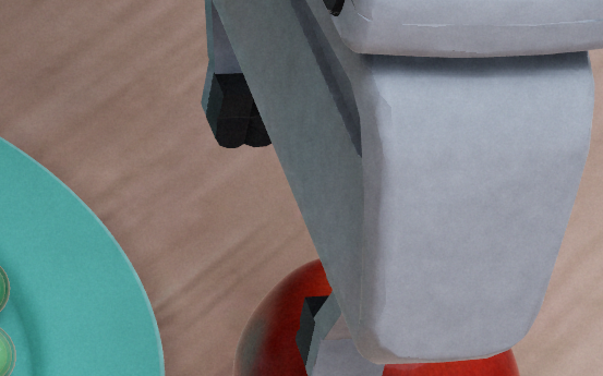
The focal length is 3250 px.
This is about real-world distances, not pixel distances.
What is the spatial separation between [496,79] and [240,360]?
18.4 cm

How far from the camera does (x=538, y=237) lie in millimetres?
687

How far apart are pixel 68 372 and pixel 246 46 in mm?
143

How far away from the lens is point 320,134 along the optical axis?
2.366 feet

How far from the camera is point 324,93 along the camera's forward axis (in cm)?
71.8

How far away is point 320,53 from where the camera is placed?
2.377ft

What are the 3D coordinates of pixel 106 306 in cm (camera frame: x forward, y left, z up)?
(89.4, 5.4, -3.3)

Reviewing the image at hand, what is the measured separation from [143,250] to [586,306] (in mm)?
131

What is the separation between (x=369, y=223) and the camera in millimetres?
680

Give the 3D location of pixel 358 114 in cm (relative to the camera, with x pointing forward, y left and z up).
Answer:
(70.5, -1.2, 1.6)

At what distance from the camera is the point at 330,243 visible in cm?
71.5

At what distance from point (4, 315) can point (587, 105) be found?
26.4 cm

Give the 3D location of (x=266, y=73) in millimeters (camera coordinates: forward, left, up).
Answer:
(755, 8, 27)

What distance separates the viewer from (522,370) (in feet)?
3.035

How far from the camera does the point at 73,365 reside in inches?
34.46

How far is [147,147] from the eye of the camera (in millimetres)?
973
